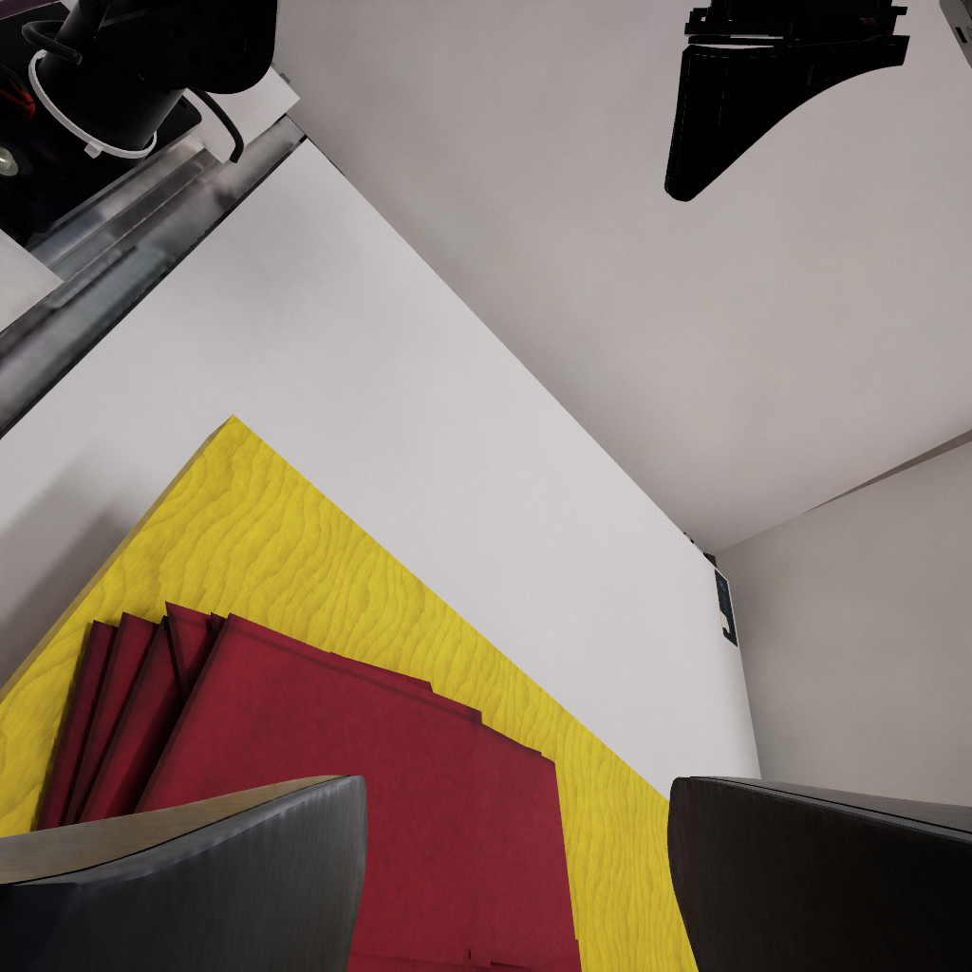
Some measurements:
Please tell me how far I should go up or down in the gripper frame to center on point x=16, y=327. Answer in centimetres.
down 3.2 centimetres
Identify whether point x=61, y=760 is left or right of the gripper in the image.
left
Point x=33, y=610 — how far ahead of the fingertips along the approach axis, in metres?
0.196 metres
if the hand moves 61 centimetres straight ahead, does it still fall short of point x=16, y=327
no
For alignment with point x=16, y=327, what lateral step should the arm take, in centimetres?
left 24.4 centimetres
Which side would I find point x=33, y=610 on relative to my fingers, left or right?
left
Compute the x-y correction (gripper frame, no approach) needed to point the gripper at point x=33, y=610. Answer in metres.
left 0.188 metres; down 0.117 metres
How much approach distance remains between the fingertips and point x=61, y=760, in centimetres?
9.2 centimetres
